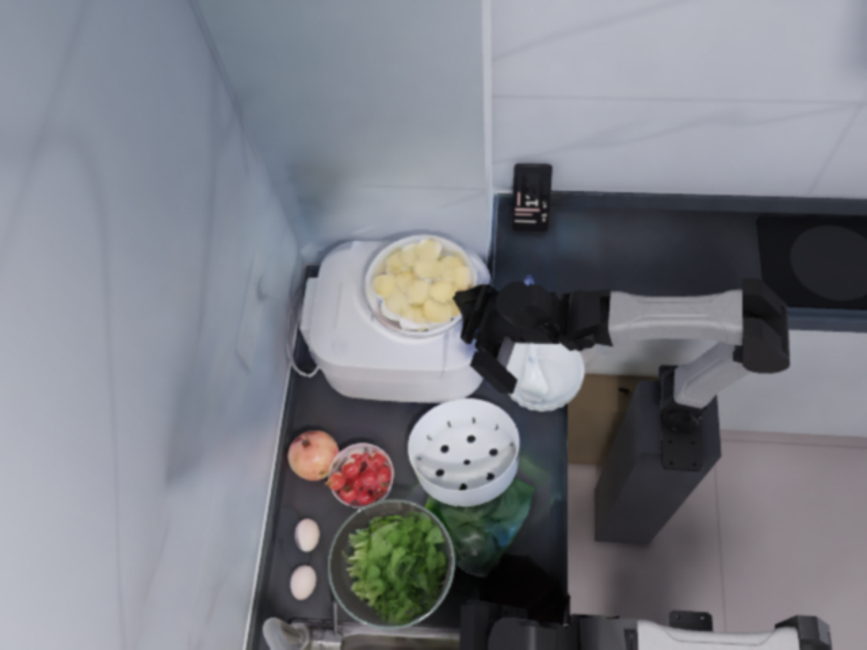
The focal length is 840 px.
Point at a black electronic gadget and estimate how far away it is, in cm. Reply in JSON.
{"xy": [534, 187], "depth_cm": 166.2}
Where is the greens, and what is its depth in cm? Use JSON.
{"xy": [377, 559], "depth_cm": 137.7}
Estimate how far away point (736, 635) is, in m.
0.968
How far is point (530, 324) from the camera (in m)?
1.229
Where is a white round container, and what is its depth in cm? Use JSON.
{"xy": [454, 420], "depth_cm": 155.6}
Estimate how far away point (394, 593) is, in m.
1.351
